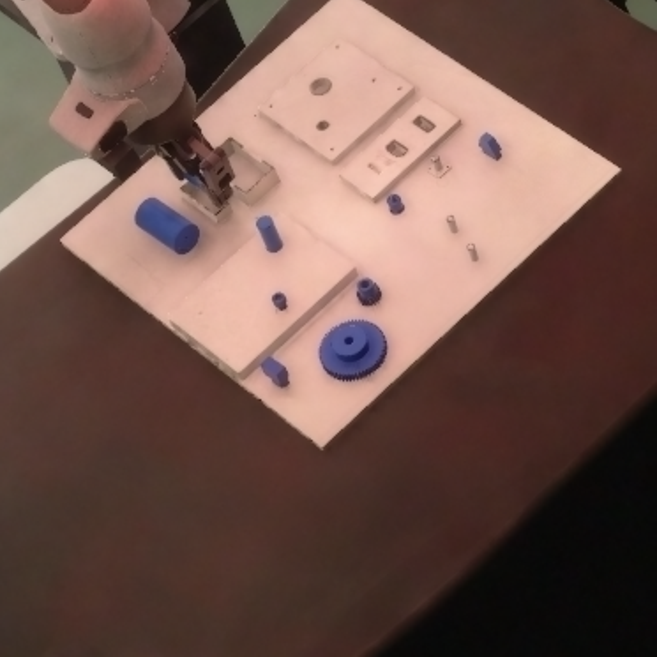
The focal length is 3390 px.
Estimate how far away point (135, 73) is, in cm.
301.0
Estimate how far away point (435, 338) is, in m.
3.050
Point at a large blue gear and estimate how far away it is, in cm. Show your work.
Position in the image: (355, 352)
Opposite edges: (323, 368), (383, 332)
Size in pixels = sqrt((383 - 323)^2 + (368 - 332)^2) = 70 px
Real size: about 6.3 cm
Distance from the camera = focal length * real size / size in pixels = 3390 * 6.3 / 70 = 305.1 cm
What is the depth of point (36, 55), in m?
4.477
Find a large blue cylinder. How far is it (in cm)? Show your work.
Position in the image: (177, 235)
Opposite edges: (139, 206), (195, 245)
Size in pixels = sqrt((195 - 139)^2 + (245 - 206)^2) = 68 px
Real size: about 6.5 cm
Distance from the camera = focal length * real size / size in pixels = 3390 * 6.5 / 68 = 324.0 cm
